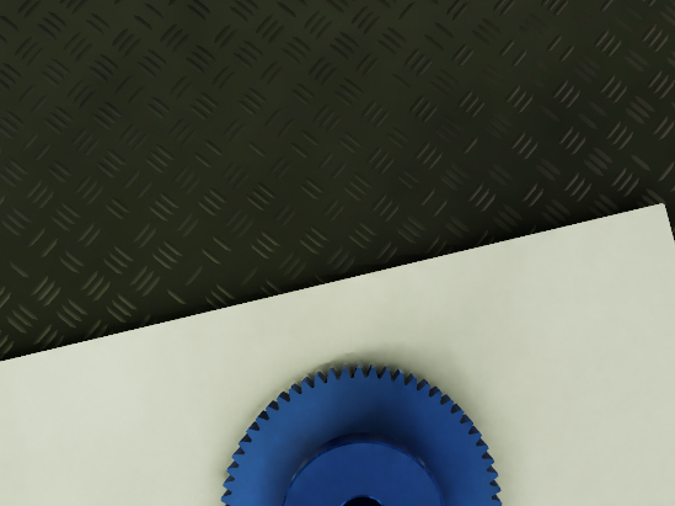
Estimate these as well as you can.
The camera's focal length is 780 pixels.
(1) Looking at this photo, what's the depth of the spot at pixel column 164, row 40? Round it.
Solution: 8 inches.
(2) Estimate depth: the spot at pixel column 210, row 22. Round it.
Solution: 8 inches.
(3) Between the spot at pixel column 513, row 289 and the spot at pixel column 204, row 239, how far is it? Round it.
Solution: 3 inches.
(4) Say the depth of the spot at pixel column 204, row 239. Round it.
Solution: 8 inches.
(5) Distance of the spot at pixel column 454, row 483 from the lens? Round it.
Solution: 7 inches.
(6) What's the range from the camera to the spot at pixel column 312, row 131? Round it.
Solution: 8 inches.
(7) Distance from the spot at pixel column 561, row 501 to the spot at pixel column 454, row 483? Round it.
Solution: 1 inch.
